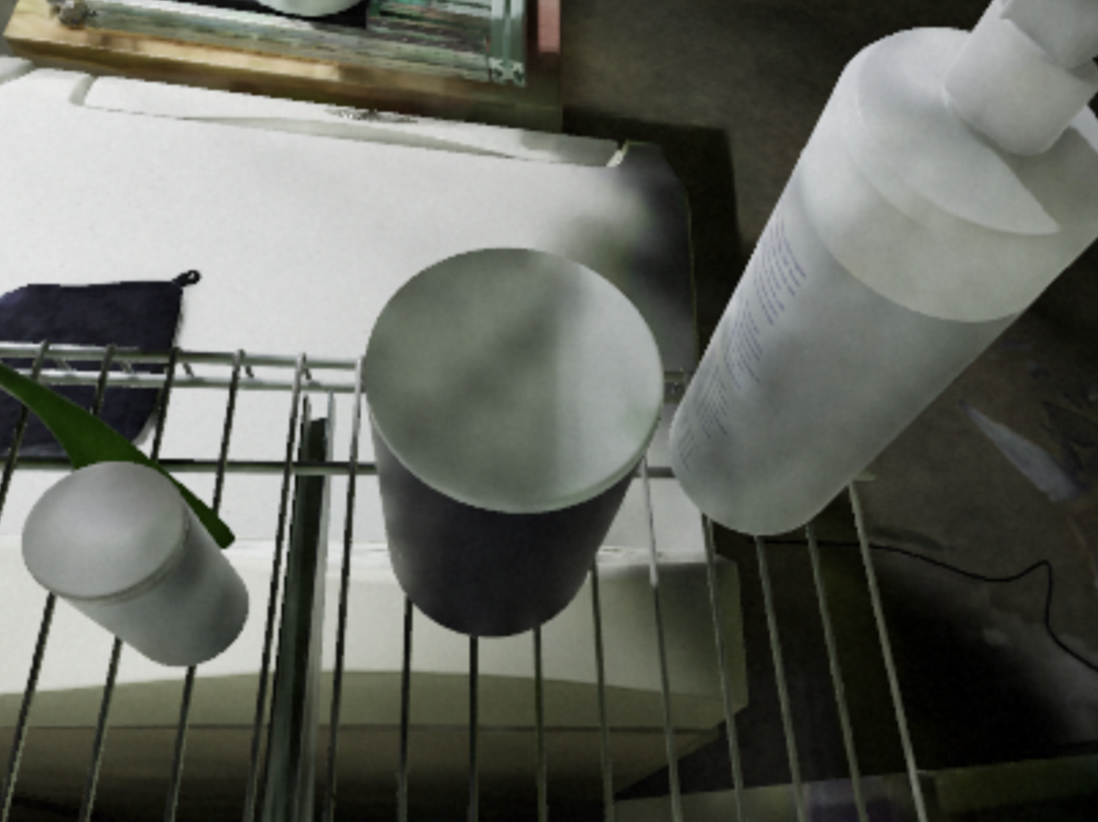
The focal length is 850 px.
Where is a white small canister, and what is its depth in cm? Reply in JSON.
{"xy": [151, 558], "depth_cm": 23.8}
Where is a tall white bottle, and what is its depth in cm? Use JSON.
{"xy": [992, 214], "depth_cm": 20.5}
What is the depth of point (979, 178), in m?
0.207
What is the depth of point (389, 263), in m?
0.782
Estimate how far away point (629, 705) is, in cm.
56.8
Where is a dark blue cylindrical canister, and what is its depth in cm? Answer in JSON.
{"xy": [468, 402], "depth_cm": 22.8}
